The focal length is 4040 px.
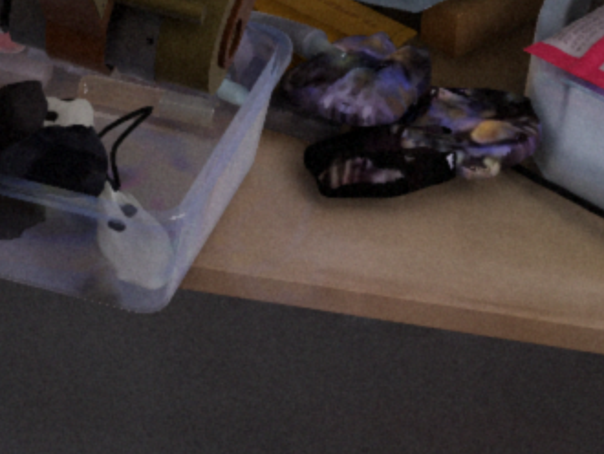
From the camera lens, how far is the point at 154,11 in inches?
75.74

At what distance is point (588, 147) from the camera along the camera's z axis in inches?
88.19

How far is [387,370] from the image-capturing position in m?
2.79

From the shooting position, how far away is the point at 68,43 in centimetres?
193.9

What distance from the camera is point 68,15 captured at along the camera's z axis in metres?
1.91

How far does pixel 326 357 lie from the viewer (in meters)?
2.79

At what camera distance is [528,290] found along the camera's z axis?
7.157ft

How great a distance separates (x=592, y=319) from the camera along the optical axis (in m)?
2.16
